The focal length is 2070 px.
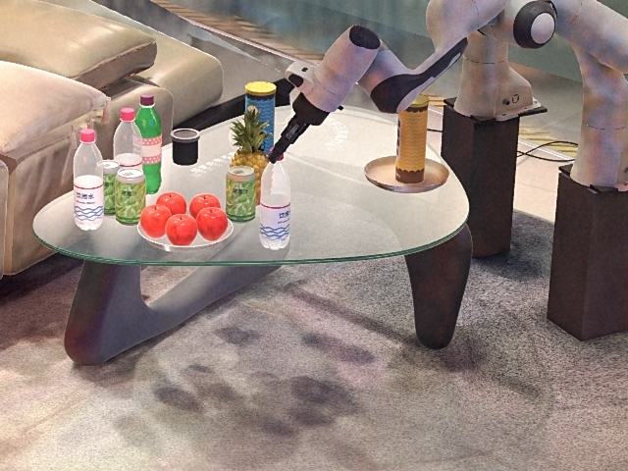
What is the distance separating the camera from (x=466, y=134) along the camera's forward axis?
519.9 centimetres

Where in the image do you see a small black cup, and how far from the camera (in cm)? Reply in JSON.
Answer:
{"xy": [189, 141], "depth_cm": 481.1}

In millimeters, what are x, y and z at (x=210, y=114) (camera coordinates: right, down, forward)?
(-282, -331, 5647)

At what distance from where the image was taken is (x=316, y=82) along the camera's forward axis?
13.864 ft

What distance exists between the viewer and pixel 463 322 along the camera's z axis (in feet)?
16.39

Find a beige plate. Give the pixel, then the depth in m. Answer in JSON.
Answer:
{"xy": [385, 173], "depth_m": 4.817}

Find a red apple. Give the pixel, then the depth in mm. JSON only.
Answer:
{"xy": [183, 232], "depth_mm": 4365}

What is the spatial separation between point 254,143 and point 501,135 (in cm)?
87.3

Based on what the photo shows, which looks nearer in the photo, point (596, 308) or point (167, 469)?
point (167, 469)

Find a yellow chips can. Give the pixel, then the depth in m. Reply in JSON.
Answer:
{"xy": [413, 173], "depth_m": 4.745}

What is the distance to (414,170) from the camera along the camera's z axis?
186.71 inches

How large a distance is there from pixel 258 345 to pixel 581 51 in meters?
1.01

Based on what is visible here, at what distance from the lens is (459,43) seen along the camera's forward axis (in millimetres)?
4327

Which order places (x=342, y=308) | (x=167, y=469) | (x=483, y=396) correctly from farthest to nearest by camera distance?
(x=342, y=308) → (x=483, y=396) → (x=167, y=469)

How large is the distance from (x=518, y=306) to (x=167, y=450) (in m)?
1.11

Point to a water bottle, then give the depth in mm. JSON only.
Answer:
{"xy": [273, 179], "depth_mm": 4347}

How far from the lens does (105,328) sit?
465.8cm

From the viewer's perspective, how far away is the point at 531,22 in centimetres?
440.7

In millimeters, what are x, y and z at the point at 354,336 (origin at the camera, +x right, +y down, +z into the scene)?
(97, 239, 4909)

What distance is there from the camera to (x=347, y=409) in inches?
180.50

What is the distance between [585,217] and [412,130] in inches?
18.35

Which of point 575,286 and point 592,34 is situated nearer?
point 592,34
